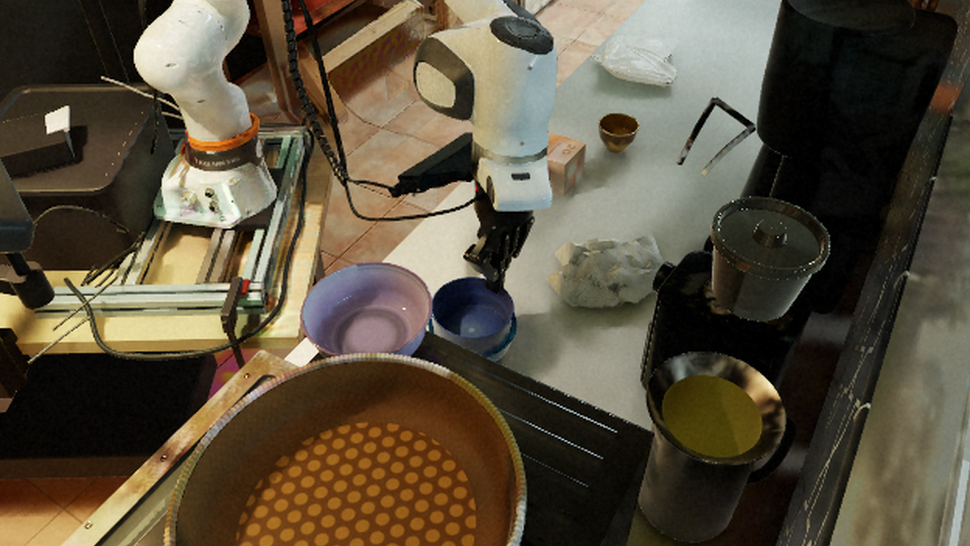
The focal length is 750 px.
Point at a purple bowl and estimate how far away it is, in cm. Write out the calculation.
Location: (400, 301)
Edges: (300, 312), (432, 307)
Span in the image = √((432 - 300)² + (312 - 307)²) = 132 px
Actual span ≈ 11.7 cm
Distance from the camera = focal length · actual span / span in the image = 750 · 11.7 / 132 = 66.5 cm
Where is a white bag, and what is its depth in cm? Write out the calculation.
Location: (644, 58)
Edges: (590, 57), (666, 61)
Span in the image = √((666 - 590)² + (61 - 57)²) = 76 px
Actual span ≈ 15.7 cm
Distance from the camera = focal length · actual span / span in the image = 750 · 15.7 / 76 = 154.9 cm
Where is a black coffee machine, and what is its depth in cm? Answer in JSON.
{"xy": [812, 154], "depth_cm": 89.6}
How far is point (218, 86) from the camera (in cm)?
121.5
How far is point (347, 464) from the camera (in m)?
0.593
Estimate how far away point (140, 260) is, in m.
1.329
